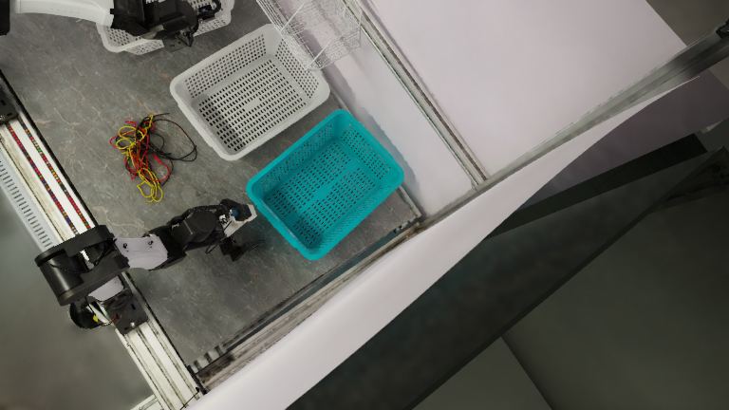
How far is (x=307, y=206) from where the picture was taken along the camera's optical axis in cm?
142.5

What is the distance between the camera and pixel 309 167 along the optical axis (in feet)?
4.764

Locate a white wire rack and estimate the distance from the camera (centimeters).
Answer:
(344, 15), 120.4 centimeters

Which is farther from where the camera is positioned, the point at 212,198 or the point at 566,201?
the point at 566,201

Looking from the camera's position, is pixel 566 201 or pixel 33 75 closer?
pixel 33 75

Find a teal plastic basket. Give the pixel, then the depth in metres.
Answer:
(328, 241), 1.338 metres

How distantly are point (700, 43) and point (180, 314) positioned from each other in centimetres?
118.5

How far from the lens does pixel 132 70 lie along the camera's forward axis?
4.646ft

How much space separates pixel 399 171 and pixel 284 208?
1.066ft

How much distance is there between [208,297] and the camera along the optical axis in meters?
1.322

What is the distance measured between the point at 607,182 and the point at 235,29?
190.7 centimetres

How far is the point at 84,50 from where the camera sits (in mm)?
1402

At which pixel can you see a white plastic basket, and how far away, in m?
(177, 90), 1.329 m

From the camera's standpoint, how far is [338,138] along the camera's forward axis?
148.5 cm

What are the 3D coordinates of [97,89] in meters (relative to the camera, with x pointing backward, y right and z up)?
(-1.385, -0.706, 0.305)

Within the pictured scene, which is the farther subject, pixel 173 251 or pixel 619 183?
pixel 619 183

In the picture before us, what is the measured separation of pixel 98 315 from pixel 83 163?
0.388 meters

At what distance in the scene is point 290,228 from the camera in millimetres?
1402

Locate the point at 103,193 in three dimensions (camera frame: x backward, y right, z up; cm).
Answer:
(-132.7, -66.0, 3.0)

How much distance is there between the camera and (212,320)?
1311mm
